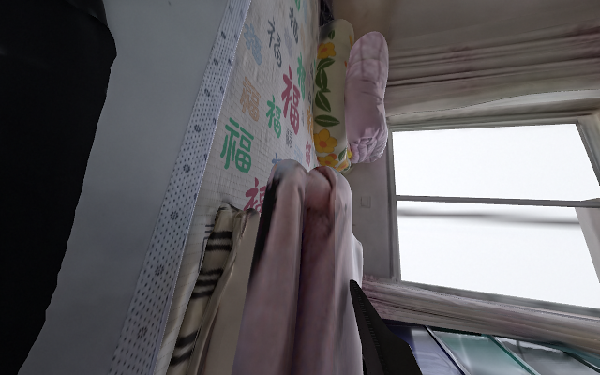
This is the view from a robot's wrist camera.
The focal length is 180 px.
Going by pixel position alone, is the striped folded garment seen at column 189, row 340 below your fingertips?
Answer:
Yes
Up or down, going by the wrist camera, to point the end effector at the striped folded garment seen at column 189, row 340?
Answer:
Down
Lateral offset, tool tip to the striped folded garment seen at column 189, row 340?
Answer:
Left: 151 millimetres
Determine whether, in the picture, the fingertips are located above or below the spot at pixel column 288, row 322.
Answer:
Above
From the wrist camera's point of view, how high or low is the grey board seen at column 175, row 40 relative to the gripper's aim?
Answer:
Up: 160 millimetres
